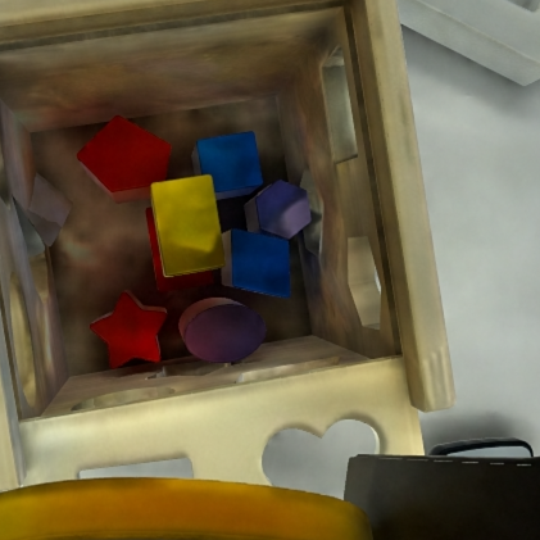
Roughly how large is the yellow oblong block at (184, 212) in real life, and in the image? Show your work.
Physical size ≈ 3.5 cm
Edge pixels: (179, 178), (195, 271)
Size in pixels = √((195 − 179)² + (271 − 178)²) = 94 px
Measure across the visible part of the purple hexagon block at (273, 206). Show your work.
Physical size ≈ 2.4 cm
Edge pixels: (261, 191), (295, 233)
Size in pixels = √((295 − 261)² + (233 − 191)²) = 54 px
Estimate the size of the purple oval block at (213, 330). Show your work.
Physical size ≈ 3.8 cm
Edge pixels: (179, 330), (265, 330)
Size in pixels = 265 − 179 = 86 px
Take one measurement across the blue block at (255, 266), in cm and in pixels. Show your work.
Physical size ≈ 2.5 cm
Edge pixels: (255, 233), (255, 292)
Size in pixels = 292 − 233 = 59 px
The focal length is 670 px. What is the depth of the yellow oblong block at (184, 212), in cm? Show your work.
Depth = focal length × physical size / size in pixels = 670 × 3.5 / 94 = 24.9 cm
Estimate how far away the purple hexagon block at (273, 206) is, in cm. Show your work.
Depth = focal length × physical size / size in pixels = 670 × 2.4 / 54 = 29.8 cm
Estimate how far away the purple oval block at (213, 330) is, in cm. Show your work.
Depth = focal length × physical size / size in pixels = 670 × 3.8 / 86 = 29.6 cm
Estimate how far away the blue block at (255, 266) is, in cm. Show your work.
Depth = focal length × physical size / size in pixels = 670 × 2.5 / 59 = 28.4 cm
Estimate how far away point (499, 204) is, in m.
0.348
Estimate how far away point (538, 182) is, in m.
0.349
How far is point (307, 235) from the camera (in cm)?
31.7
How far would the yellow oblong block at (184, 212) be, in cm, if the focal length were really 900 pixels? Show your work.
Depth = focal length × physical size / size in pixels = 900 × 3.5 / 94 = 33.5 cm
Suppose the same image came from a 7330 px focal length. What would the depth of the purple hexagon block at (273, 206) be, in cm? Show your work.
Depth = focal length × physical size / size in pixels = 7330 × 2.4 / 54 = 325.8 cm
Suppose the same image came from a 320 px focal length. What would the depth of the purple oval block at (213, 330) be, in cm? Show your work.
Depth = focal length × physical size / size in pixels = 320 × 3.8 / 86 = 14.1 cm
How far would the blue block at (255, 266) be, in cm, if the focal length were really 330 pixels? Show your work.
Depth = focal length × physical size / size in pixels = 330 × 2.5 / 59 = 14.0 cm
